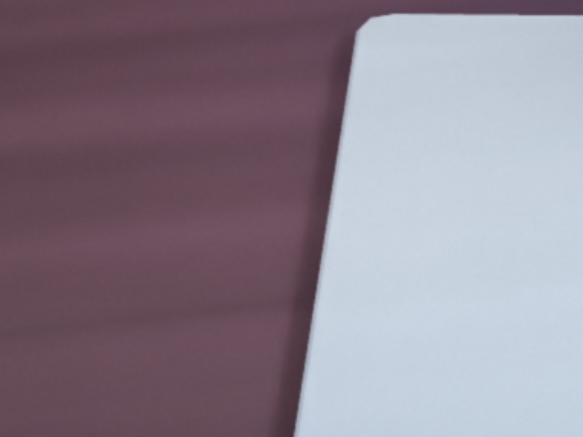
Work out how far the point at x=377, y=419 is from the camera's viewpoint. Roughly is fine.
~0.51 meters

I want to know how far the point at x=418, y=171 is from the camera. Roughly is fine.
~0.57 meters

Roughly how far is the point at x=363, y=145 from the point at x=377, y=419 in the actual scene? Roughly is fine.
~0.08 meters

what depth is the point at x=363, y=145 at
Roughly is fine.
~0.58 meters

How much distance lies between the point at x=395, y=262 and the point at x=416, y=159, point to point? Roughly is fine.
~0.03 meters

